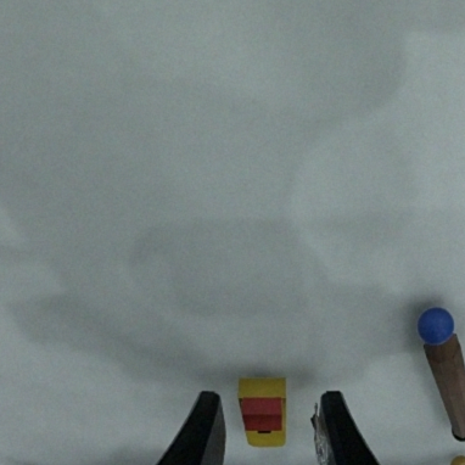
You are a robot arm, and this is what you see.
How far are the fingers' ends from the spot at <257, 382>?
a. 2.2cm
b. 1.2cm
b. 1.2cm
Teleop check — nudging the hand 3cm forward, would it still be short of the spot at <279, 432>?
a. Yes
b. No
b. No
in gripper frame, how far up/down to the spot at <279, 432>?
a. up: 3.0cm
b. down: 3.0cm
b. down: 3.0cm
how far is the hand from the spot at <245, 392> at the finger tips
1.1cm.
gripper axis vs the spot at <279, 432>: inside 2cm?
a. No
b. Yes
a. No
